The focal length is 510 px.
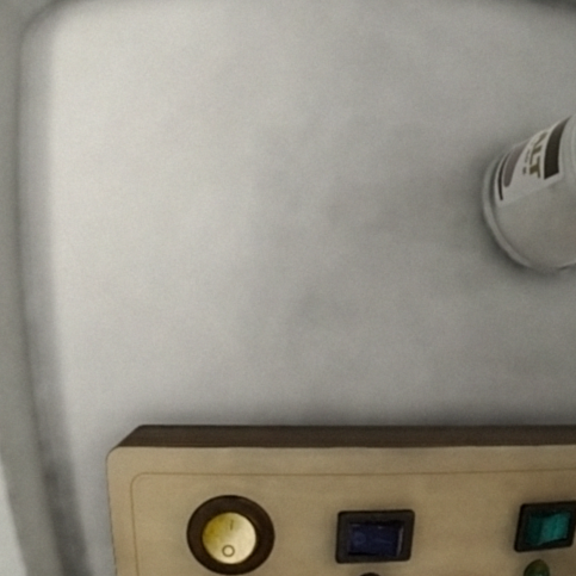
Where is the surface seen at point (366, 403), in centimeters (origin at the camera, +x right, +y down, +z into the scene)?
(2.4, 3.5, 15.4)

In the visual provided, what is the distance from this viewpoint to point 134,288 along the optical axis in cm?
15.2

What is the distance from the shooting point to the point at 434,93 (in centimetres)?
16.3

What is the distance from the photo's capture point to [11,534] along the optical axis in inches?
4.78

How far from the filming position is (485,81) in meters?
0.165

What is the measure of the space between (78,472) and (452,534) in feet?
0.382

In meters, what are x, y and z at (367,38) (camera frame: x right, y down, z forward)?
(0.027, -0.087, 0.163)

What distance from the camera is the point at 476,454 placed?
126 mm

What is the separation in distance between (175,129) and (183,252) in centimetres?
4.0

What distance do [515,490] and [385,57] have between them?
0.142 m

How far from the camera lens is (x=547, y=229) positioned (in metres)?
0.132

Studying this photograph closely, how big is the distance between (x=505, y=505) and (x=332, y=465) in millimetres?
52

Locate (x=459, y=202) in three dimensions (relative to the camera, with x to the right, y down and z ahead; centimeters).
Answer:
(5.5, -2.9, 16.0)

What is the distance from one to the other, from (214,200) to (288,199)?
0.022 meters

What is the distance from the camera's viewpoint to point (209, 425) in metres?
0.149

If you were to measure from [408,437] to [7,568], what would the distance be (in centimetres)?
12.6

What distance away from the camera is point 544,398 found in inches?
6.19

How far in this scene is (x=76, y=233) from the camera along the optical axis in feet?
0.500
